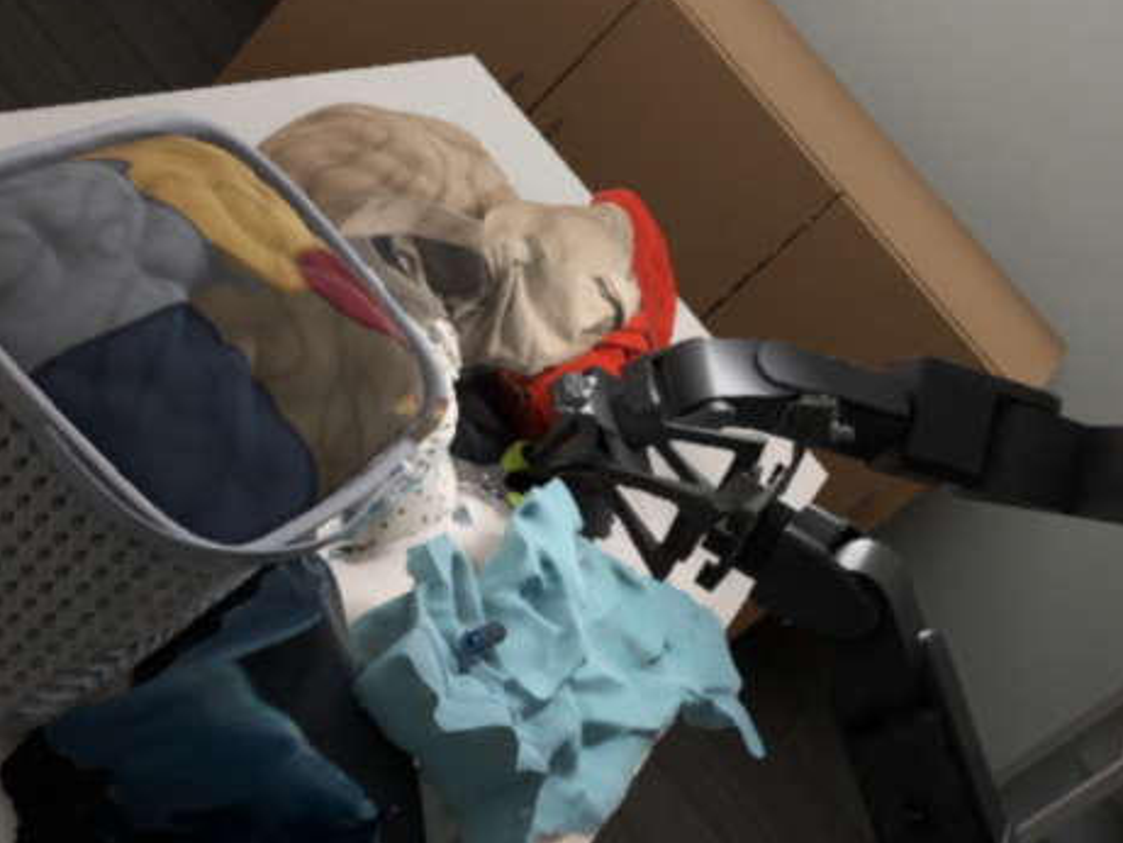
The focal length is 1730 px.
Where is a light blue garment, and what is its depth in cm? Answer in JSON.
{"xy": [439, 700], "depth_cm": 116.0}
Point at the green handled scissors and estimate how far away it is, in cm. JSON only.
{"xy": [498, 471], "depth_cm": 150.7}
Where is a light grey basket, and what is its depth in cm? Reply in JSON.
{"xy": [103, 654], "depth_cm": 94.1}
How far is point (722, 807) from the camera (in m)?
2.843
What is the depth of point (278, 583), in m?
1.100
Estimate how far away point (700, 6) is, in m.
2.706
